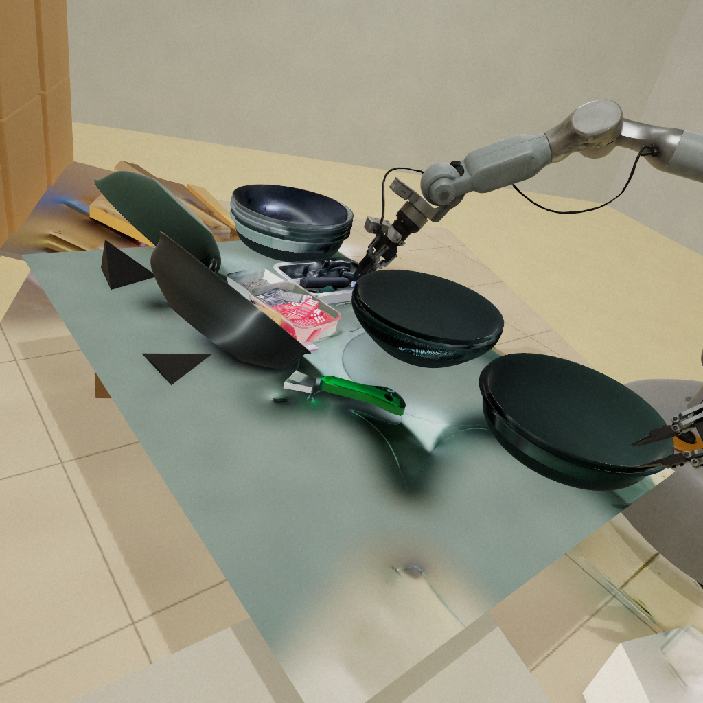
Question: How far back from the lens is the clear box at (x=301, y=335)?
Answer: 1134 millimetres

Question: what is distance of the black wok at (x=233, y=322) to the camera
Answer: 872 millimetres

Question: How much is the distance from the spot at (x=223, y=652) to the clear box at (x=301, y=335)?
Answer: 624 millimetres

